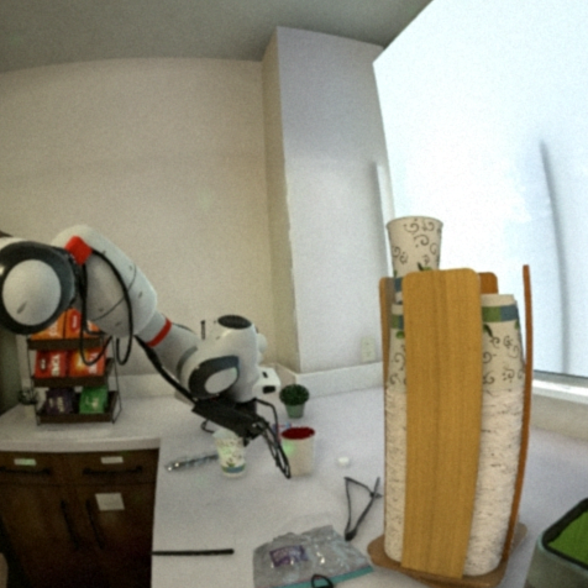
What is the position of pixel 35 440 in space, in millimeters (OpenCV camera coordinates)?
(-901, 512, 984)

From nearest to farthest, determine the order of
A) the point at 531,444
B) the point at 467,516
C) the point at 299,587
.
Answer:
the point at 467,516 → the point at 299,587 → the point at 531,444

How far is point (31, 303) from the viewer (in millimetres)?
307

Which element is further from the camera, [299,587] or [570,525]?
[299,587]

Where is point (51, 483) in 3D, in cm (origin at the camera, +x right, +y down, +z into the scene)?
(-87.6, 68.6, 99.7)

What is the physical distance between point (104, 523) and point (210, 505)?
739mm

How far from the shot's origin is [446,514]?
1.292ft

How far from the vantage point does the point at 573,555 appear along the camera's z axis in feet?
0.74

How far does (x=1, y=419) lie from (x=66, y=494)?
0.47 metres

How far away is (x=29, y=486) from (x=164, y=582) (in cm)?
96.3

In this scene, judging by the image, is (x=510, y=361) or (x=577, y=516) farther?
(x=510, y=361)

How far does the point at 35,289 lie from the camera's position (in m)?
0.31

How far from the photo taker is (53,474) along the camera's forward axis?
1004 mm

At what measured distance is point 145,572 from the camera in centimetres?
107.5

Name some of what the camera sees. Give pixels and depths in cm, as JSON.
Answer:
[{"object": "wooden cup holder", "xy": [444, 442], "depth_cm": 40.1}, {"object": "dark cabinet drawer", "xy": [120, 462], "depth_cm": 108.7}, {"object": "patterned paper cup", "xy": [236, 458], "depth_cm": 83.2}, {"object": "clear zip bag", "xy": [285, 556], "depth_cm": 47.8}]

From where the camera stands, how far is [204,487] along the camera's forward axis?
0.78 meters

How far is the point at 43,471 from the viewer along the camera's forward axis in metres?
0.96

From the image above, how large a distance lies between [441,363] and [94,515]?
4.360 feet
